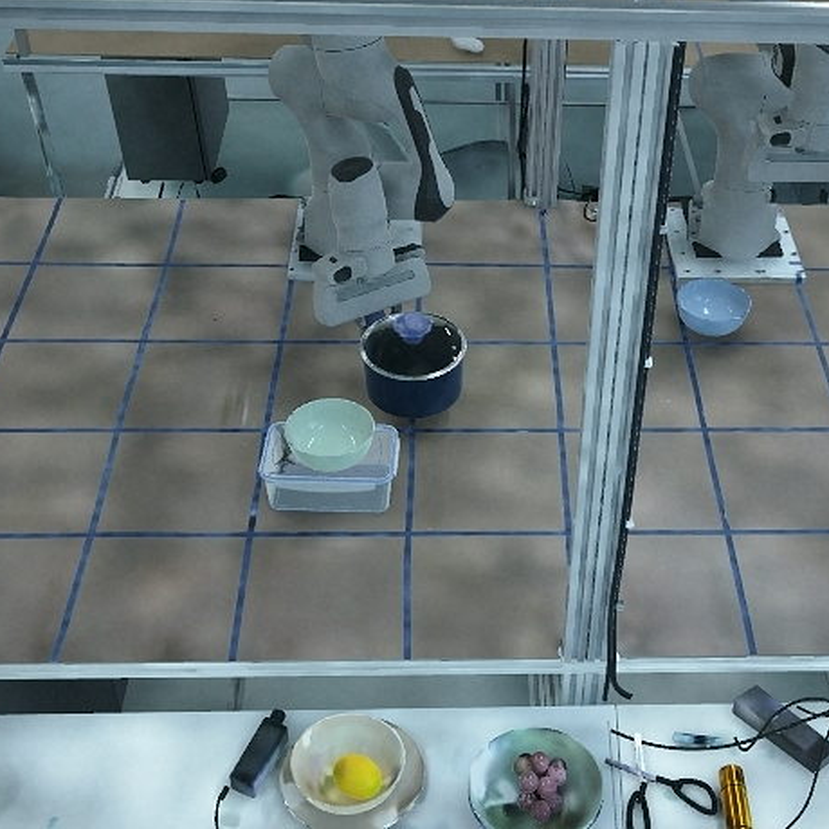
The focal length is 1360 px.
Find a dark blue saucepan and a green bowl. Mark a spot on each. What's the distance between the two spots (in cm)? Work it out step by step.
Dark blue saucepan: pixel (433, 391), depth ≈ 218.0 cm
Green bowl: pixel (334, 447), depth ≈ 208.6 cm
Gap across the image ≈ 16.8 cm
Depth gap = 218.0 − 208.6 = 9.4 cm
Total distance = √(gap across the image² + depth gap²) = √(16.8² + 9.4²) = 19.3 cm
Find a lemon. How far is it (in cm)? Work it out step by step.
Location: (357, 775)
Edges: (339, 758), (375, 794)
Span in the image = √((375 − 339)² + (794 − 758)²) = 51 px
Real span ≈ 6.5 cm
Distance = focal length × real span / span in the image = 1360 × 6.5 / 51 = 173.3 cm
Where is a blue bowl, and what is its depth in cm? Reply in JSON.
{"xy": [696, 303], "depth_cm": 252.7}
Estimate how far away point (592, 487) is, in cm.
168.6
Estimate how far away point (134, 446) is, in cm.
219.3
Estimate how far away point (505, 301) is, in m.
2.538
